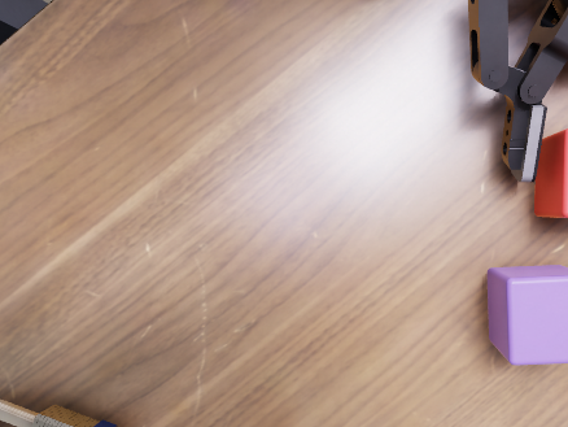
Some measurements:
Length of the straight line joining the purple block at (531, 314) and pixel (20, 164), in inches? 11.0
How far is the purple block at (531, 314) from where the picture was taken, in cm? 19.9
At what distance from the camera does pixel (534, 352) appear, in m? 0.199
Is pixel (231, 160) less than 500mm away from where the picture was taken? yes
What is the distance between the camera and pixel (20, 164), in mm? 289
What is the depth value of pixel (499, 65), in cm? 19.4
